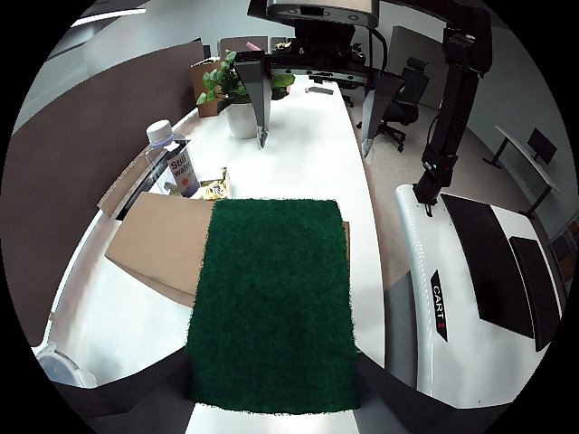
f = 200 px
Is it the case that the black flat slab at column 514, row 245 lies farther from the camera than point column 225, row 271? Yes.
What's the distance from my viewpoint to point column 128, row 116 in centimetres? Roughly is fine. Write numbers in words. Forty centimetres.
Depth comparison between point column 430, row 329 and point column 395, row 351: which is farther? Point column 395, row 351.
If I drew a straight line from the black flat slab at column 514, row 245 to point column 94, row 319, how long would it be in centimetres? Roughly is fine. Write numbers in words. One hundred ten centimetres.
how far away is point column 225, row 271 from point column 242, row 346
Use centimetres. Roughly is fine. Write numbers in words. Three centimetres.
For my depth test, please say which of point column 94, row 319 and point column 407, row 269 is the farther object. Point column 407, row 269.
